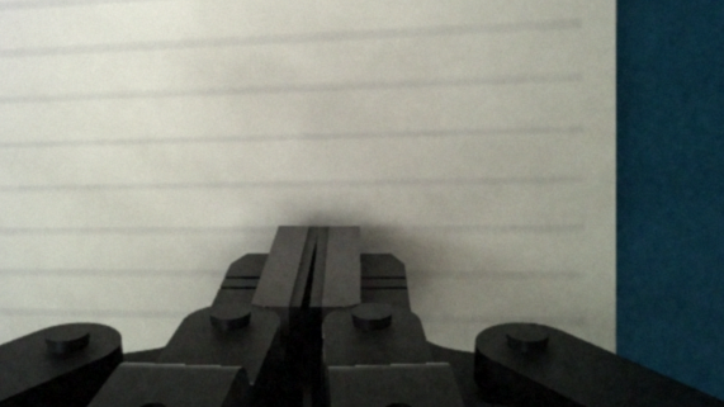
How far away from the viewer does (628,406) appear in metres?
0.093

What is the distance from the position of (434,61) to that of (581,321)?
49 millimetres

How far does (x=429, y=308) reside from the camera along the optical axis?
15.8cm

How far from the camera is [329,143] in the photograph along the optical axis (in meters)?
0.153

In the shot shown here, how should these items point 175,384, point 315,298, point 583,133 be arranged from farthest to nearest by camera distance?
1. point 583,133
2. point 315,298
3. point 175,384

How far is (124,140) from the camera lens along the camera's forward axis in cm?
16.1

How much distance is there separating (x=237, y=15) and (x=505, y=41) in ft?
0.142

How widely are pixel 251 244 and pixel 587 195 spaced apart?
5.8 cm

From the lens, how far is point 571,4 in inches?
5.45

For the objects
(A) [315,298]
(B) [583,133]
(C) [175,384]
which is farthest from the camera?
(B) [583,133]

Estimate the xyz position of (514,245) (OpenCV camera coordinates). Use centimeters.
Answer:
(2.5, 0.7, 15.1)

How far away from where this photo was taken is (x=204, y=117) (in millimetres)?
156

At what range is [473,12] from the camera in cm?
14.2

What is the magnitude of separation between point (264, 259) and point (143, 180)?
0.097 ft

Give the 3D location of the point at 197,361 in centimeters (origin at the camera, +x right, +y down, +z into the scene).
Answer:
(-1.8, 1.8, 10.3)

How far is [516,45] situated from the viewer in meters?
0.142

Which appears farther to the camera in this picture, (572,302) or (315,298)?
(572,302)

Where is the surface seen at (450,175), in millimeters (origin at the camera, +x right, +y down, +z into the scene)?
(14, -5, 150)

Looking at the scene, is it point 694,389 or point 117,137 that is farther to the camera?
point 117,137

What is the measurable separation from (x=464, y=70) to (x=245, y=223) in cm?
4.7

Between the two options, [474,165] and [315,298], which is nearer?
[315,298]

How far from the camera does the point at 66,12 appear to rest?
0.513 feet

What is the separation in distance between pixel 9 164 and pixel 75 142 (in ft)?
0.047
